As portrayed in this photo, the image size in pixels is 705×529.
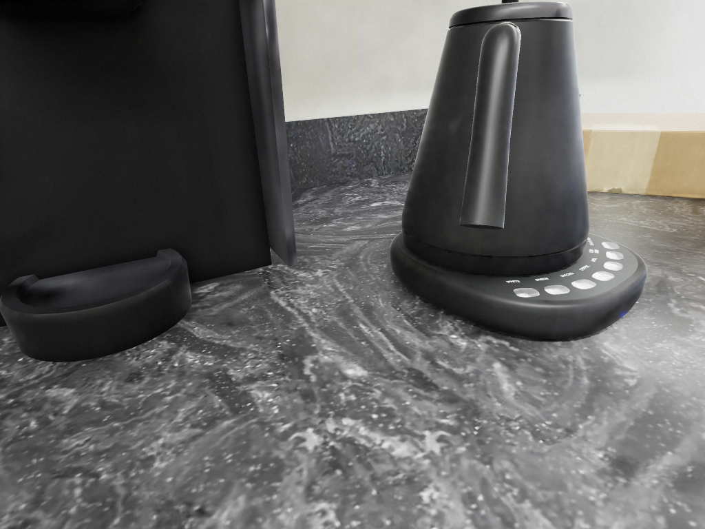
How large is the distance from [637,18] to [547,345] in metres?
0.970

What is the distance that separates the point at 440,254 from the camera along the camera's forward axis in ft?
1.023

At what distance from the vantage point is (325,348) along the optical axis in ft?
0.925

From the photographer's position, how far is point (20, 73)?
0.928 ft

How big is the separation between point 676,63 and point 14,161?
129.0 centimetres

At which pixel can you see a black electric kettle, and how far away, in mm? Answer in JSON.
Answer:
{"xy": [483, 152], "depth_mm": 223}

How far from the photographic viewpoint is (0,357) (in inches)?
11.31

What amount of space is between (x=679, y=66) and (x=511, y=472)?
4.031ft

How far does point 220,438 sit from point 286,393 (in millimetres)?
42

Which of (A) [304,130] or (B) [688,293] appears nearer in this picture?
(B) [688,293]

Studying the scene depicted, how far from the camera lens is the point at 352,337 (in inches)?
11.51

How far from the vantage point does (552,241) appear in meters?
0.290

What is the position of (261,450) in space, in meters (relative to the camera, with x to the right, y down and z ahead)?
(-0.043, 0.089, 0.207)

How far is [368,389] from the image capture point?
24.4 centimetres

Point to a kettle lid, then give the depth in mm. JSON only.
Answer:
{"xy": [520, 9], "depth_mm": 261}

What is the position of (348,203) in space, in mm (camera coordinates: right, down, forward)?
(-5, -82, 585)

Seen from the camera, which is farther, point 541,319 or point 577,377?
point 541,319

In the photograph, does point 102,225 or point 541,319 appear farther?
point 102,225

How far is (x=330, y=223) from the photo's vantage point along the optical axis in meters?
0.512
